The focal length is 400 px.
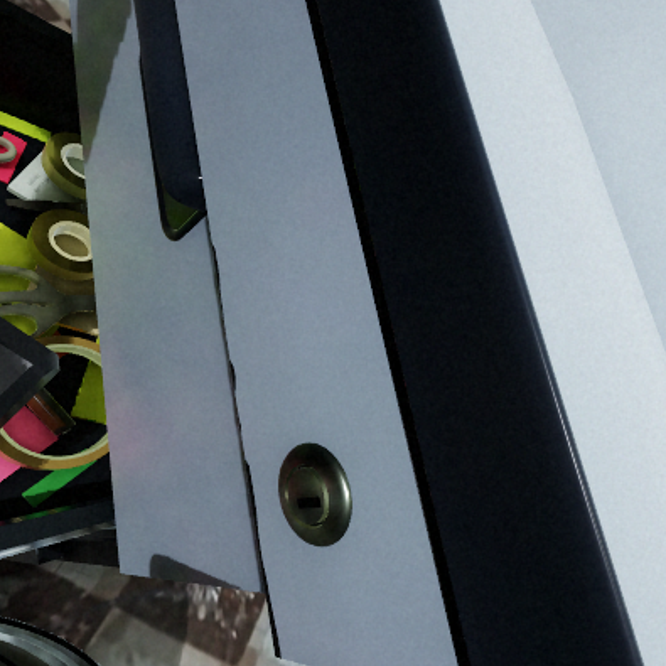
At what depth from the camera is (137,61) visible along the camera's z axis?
21.1cm

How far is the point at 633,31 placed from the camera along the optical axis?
46.3cm

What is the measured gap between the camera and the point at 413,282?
0.07 meters

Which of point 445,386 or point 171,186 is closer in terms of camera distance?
point 445,386

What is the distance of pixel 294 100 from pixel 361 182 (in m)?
0.03

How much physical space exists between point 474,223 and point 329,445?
0.05 metres

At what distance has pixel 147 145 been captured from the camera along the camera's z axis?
200 mm

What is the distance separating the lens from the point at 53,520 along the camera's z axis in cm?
21.4

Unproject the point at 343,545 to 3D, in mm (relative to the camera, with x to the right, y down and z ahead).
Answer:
(3, 45, 83)

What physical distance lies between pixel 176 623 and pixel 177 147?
0.57 meters

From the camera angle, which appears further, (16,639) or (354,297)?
(16,639)

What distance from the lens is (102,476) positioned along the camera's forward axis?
1.029 feet

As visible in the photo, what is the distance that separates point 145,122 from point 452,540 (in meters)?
0.22

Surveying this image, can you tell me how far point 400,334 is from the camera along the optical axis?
7.5 centimetres

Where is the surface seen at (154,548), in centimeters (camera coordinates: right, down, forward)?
(-7.7, 9.6, 18.2)

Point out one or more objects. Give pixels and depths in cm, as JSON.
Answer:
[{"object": "small yellow tape roll", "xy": [69, 270], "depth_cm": 31.8}, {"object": "large tape roll", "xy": [14, 454], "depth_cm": 26.6}]

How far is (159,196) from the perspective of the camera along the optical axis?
0.608 ft

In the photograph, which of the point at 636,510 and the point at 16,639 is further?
the point at 16,639
